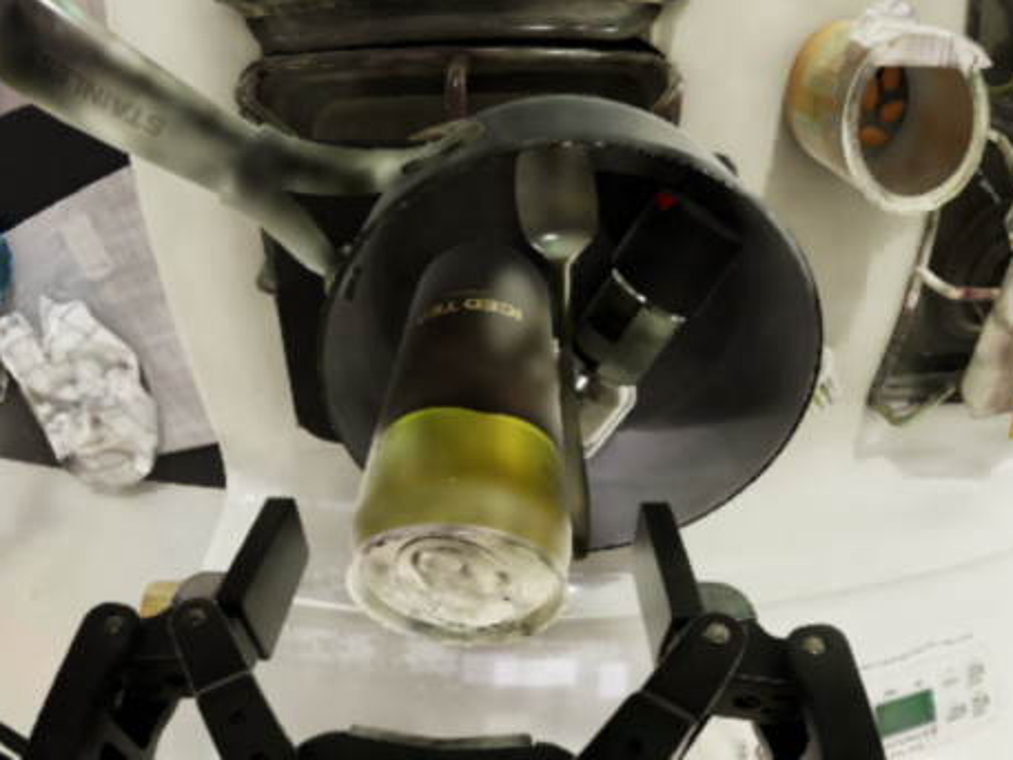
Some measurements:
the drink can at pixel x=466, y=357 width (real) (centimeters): 5.1
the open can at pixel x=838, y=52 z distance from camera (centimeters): 20.1
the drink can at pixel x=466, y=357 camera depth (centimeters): 16.1
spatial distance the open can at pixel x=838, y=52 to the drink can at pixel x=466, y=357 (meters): 0.206
